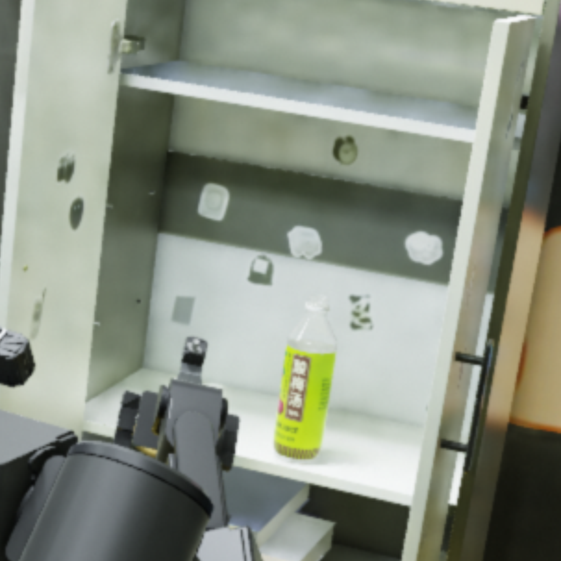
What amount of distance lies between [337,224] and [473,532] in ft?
1.52

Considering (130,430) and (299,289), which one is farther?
(299,289)

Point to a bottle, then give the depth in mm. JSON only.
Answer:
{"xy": [315, 350], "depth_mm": 1858}

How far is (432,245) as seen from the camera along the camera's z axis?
2069 millimetres

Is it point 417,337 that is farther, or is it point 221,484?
point 417,337

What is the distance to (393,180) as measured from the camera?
207.3 cm

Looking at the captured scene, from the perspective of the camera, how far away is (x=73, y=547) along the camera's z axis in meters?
1.08

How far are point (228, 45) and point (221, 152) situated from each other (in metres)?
0.15

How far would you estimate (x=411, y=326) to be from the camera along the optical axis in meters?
2.10

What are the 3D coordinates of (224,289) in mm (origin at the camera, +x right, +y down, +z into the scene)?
(-79, 13, 2168)

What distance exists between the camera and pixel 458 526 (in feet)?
5.94

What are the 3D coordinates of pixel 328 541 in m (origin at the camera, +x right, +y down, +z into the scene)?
(0.066, 0.354, 2.059)

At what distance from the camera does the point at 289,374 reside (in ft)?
6.15

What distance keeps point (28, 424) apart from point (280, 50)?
100.4cm

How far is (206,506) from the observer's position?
3.727ft

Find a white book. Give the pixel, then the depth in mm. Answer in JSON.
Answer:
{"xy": [300, 556], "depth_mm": 1939}

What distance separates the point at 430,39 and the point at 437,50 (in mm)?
17

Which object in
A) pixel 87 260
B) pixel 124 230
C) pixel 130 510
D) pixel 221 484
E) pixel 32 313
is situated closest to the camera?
pixel 130 510

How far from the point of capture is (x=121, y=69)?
6.281ft
